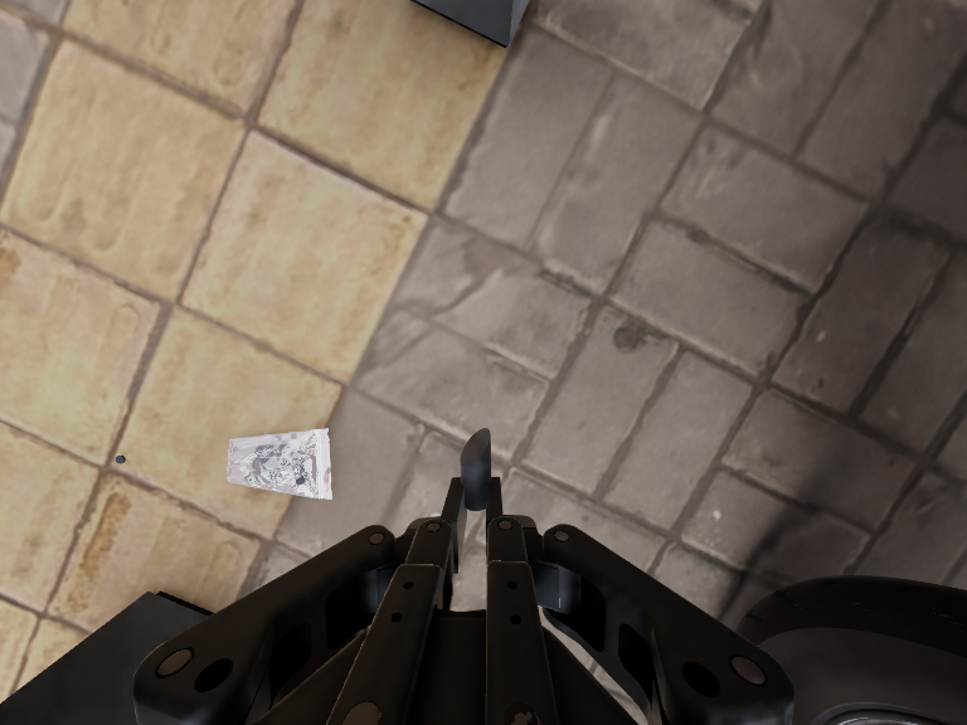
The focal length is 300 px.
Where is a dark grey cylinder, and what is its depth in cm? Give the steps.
Location: (479, 452)
Edge pixels: (475, 432), (475, 510)
Span in pixels = 510 − 432 = 78 px
Actual span ≈ 3.5 cm
Distance = focal length × actual span / span in pixels = 300 × 3.5 / 78 = 13.5 cm
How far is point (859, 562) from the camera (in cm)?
34.4
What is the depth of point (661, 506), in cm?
33.9
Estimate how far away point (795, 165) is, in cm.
30.6
